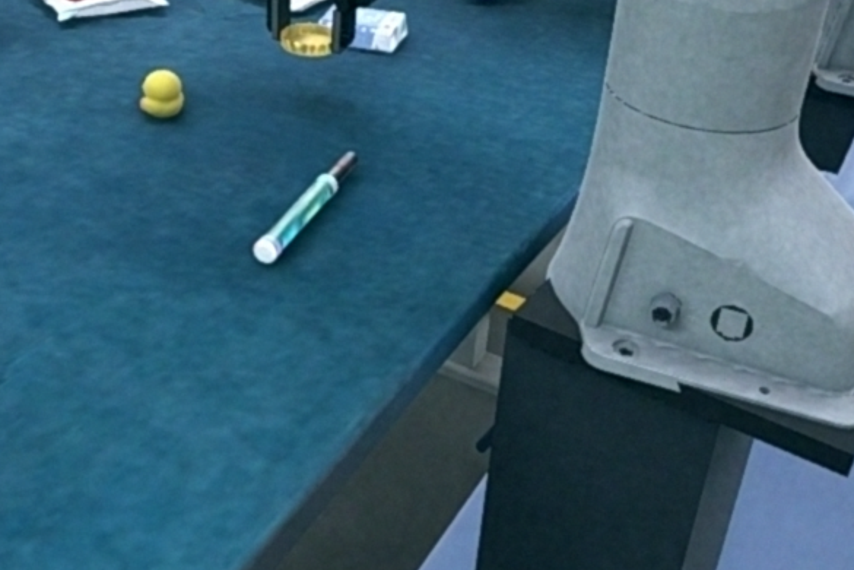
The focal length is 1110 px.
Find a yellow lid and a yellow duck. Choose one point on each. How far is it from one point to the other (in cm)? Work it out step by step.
Yellow lid: pixel (307, 32), depth ≈ 93.4 cm
Yellow duck: pixel (167, 101), depth ≈ 86.8 cm
Offset across the image ≈ 12.1 cm
Depth offset = 93.4 − 86.8 = 6.6 cm
Distance = √(offset across the image² + depth offset²) = √(12.1² + 6.6²) = 13.8 cm
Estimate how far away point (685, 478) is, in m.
0.658
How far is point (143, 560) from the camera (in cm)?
49.9
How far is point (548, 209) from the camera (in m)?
0.798
